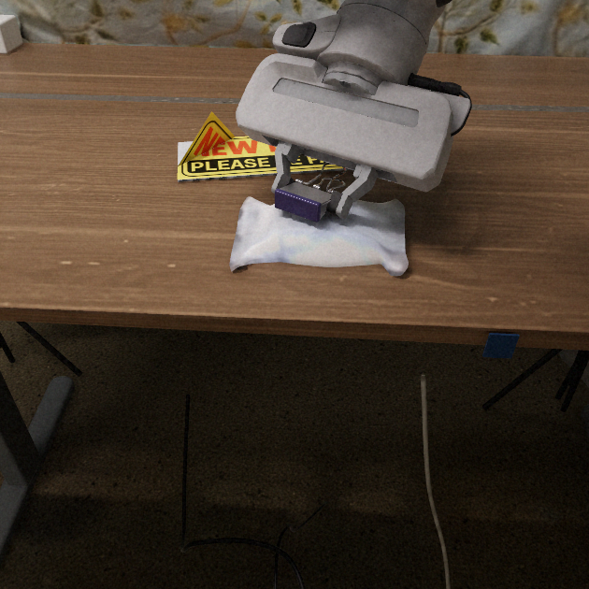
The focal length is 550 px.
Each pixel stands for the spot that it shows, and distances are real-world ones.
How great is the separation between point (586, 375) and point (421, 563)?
0.778 metres

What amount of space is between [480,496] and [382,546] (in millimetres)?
276

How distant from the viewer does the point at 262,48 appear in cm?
101.2

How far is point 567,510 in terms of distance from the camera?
4.270 feet

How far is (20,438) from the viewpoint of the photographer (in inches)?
49.58

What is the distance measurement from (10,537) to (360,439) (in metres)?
0.844

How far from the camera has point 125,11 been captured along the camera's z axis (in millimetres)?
981

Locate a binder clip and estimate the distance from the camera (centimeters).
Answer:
(290,198), 47.8 centimeters

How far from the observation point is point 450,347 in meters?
1.724

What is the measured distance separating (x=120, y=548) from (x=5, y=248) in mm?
944

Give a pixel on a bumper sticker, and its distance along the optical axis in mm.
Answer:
(228,158), 646 mm

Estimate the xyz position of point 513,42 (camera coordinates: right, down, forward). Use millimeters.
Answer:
(395, -454, 996)

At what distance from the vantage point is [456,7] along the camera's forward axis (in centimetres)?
95.9

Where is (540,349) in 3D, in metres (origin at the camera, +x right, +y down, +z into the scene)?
(0.766, 0.170, 1.721)

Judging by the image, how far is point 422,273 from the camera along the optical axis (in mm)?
482

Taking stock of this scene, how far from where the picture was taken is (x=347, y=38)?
463 mm

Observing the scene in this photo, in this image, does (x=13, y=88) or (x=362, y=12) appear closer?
(x=362, y=12)

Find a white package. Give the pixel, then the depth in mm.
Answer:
(288,238), 486 mm

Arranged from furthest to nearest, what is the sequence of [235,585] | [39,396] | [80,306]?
[39,396] → [235,585] → [80,306]
